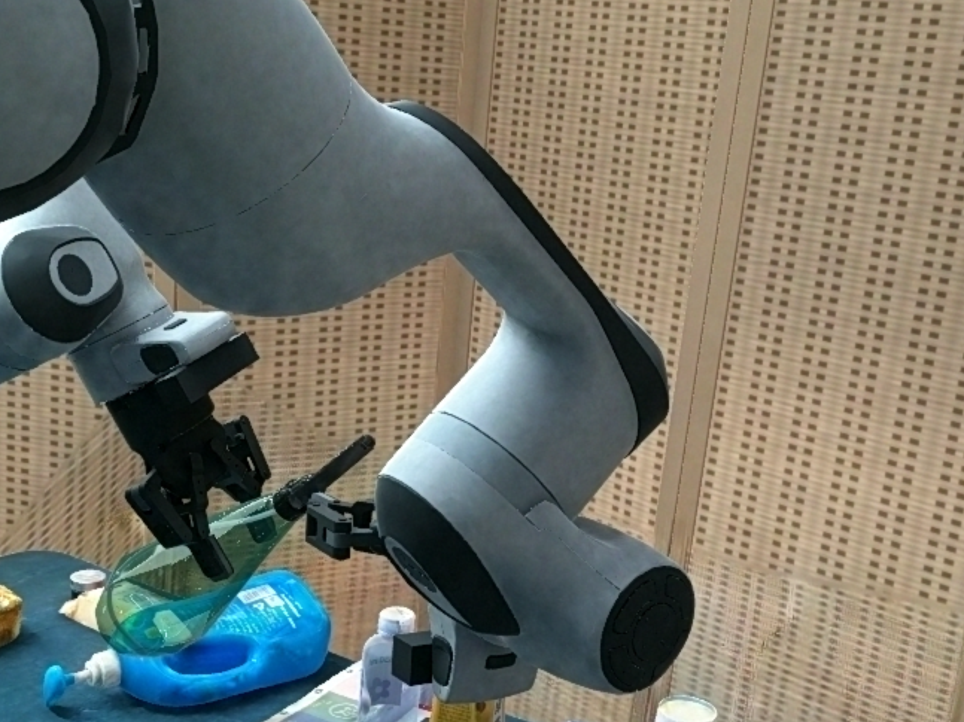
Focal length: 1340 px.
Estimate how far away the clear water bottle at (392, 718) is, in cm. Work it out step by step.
Actual size ≈ 5.4 cm
Edges: (357, 715), (416, 721)
Size in the image = √((416 − 357)² + (721 − 715)²) = 59 px
Depth = focal length × actual size / size in the image = 1340 × 5.4 / 59 = 122.6 cm
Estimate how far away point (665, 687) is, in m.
1.946
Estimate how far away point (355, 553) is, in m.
2.201
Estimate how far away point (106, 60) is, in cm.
38.3
